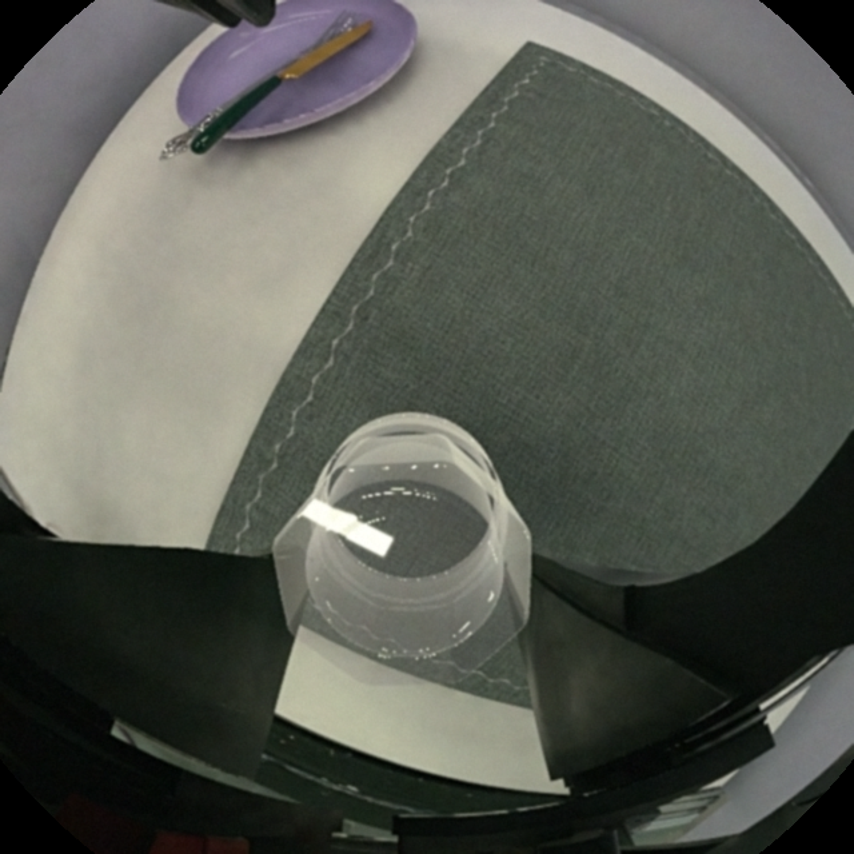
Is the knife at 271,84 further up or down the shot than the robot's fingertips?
up
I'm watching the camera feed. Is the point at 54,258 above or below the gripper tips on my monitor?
above
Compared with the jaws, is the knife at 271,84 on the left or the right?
left
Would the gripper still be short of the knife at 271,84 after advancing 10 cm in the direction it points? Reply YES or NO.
YES
